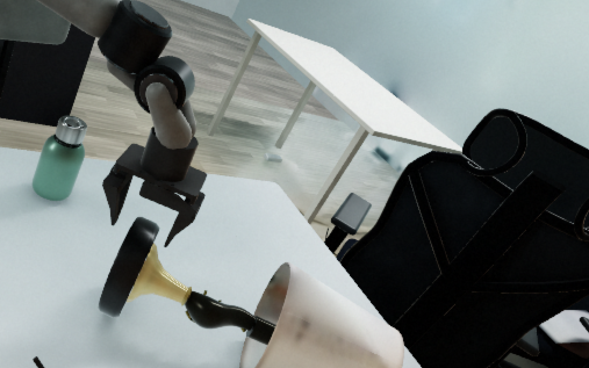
viewer distance to the table lamp at (x=287, y=327)	63 cm
larger camera distance pixel (x=64, y=121) or the chair at (x=524, y=225)	The chair at (x=524, y=225)
camera-to-pixel (x=471, y=303) distance	138 cm
camera proximity pixel (x=138, y=148) vs pixel (x=364, y=120)	Pixel (x=138, y=148)
depth of pixel (x=517, y=214)	119 cm
pixel (x=501, y=192) depth from viewpoint	120 cm
distance from camera to pixel (x=545, y=332)	216 cm
